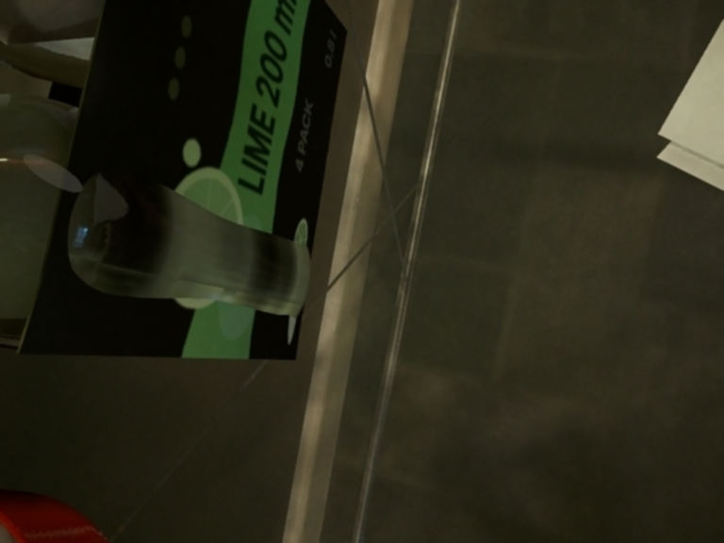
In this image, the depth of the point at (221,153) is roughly 17 cm.
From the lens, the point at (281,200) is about 20 cm away.
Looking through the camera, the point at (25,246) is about 12 cm away.
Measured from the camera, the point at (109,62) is 13 cm away.
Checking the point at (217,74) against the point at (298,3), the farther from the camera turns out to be the point at (298,3).
